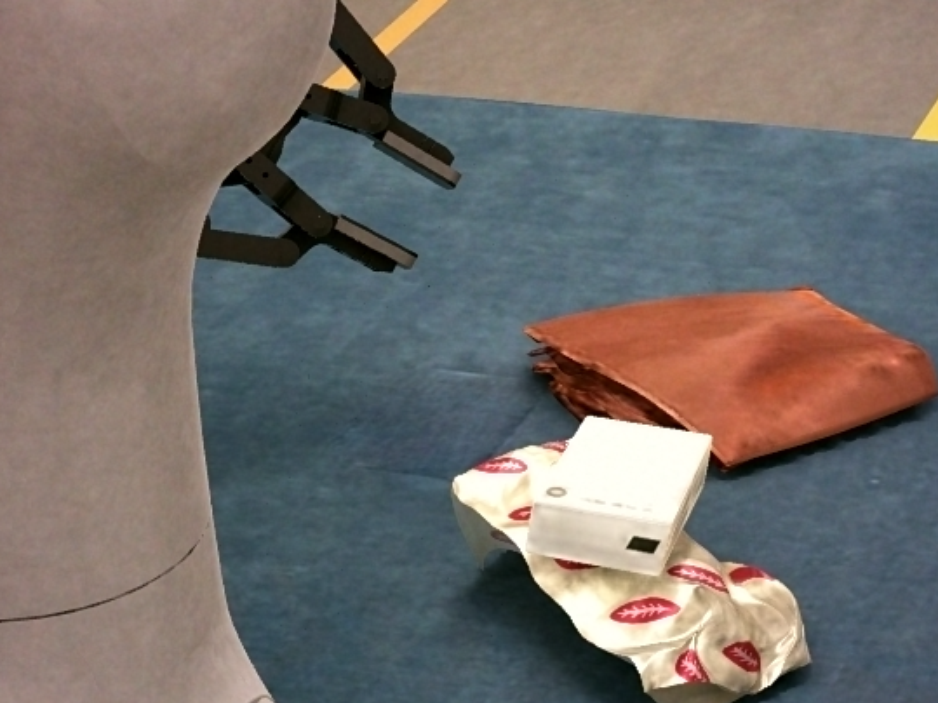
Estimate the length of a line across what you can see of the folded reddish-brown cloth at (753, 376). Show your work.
Actual span ≈ 16.0 cm
Edge pixels: (562, 404), (925, 352)
Apparent span = √((925 − 562)² + (404 − 352)²) = 367 px
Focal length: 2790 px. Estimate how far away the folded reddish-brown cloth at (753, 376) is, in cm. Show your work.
Depth = focal length × actual span ÷ apparent span = 2790 × 16.0 ÷ 367 = 121.6 cm
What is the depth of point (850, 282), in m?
1.333
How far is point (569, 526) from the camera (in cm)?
102.8
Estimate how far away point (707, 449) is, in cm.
106.9
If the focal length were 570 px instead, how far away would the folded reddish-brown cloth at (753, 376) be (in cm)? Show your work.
Depth = focal length × actual span ÷ apparent span = 570 × 16.0 ÷ 367 = 24.9 cm
